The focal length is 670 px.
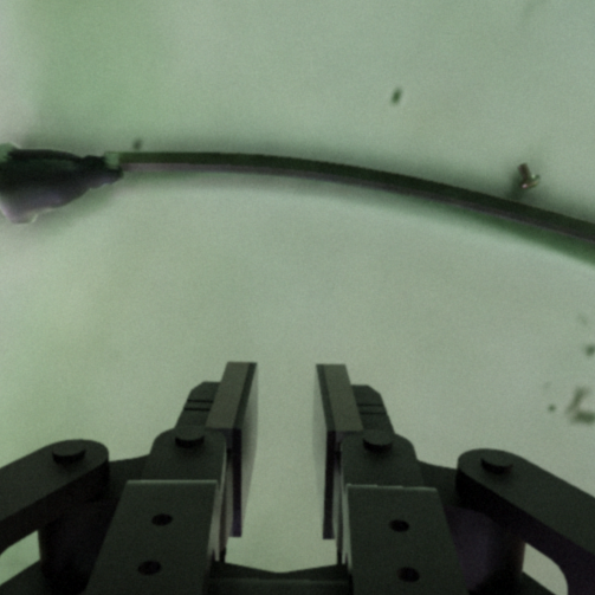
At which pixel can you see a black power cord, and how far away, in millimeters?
(37, 182), 216 millimeters

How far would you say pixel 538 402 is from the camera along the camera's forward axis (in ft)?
0.829

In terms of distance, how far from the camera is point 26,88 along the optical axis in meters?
0.227

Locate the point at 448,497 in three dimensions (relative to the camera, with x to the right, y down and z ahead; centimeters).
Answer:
(2.4, 3.2, 10.6)

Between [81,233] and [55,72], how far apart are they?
5.5 cm

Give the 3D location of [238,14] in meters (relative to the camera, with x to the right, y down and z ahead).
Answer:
(-0.019, -0.093, 0.221)

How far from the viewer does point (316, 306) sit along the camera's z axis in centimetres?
24.5

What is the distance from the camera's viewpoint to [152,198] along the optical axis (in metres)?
0.236

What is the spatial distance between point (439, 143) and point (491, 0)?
0.047 m

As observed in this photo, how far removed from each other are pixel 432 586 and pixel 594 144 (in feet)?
0.649

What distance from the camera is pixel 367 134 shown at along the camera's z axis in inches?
9.03

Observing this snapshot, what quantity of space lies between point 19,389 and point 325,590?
0.207 metres

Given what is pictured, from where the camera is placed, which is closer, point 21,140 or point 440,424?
point 21,140

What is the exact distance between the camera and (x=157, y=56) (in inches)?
8.83

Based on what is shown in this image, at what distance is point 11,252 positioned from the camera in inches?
9.52

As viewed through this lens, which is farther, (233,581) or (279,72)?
(279,72)

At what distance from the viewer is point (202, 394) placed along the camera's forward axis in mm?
143

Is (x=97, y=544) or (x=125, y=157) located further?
(x=125, y=157)
